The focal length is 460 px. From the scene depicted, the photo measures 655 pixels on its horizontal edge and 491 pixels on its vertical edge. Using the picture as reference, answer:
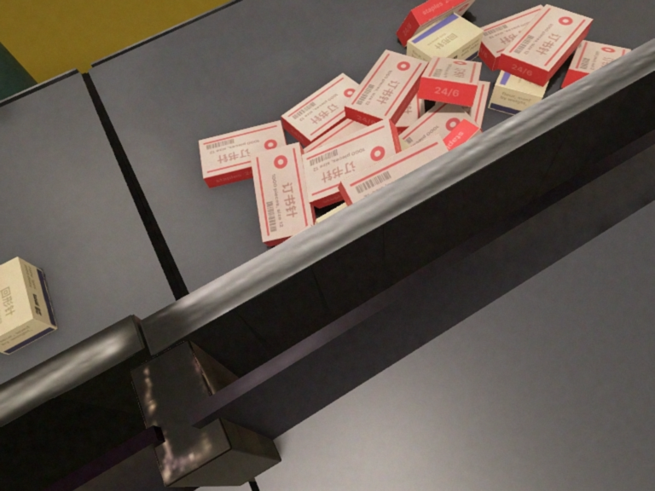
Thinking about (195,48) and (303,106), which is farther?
(195,48)

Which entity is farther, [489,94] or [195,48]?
[195,48]

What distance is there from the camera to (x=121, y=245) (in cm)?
34.6

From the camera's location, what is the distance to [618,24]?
403mm

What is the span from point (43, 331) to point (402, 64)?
1.079ft

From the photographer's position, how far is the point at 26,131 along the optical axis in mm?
413

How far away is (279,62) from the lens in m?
0.422

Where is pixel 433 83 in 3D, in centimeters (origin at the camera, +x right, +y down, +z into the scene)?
(7.2, -11.0, 31.1)

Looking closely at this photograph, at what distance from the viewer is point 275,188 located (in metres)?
0.326

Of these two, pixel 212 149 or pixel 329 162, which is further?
pixel 212 149

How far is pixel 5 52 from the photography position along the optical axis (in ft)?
2.340

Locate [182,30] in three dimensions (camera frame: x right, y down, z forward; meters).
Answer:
(-0.146, -0.216, 0.458)

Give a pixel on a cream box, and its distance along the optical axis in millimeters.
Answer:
(521,90), 345 millimeters

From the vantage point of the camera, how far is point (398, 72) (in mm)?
360

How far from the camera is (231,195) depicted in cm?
35.8

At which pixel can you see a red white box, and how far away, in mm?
[272,179], 328 mm

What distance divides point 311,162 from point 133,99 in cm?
20.7

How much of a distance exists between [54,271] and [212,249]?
121mm

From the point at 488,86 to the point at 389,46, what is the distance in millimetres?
106
